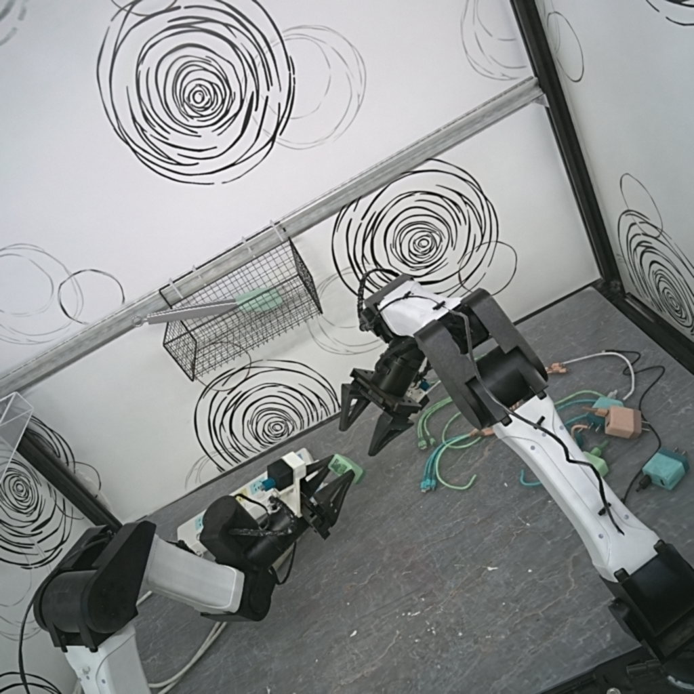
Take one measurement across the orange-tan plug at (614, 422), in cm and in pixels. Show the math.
Actual size ≈ 4.4 cm
Edge pixels: (612, 435), (618, 406)
Apparent size = √((618 − 612)² + (435 − 406)²) = 30 px
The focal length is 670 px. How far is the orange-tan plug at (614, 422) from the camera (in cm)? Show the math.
Depth = focal length × actual size / apparent size = 670 × 4.4 / 30 = 98.3 cm
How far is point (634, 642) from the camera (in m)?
0.775
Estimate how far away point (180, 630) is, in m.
1.143
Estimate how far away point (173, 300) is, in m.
1.246
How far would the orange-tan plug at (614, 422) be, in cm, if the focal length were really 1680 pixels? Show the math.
Depth = focal length × actual size / apparent size = 1680 × 4.4 / 30 = 246.4 cm
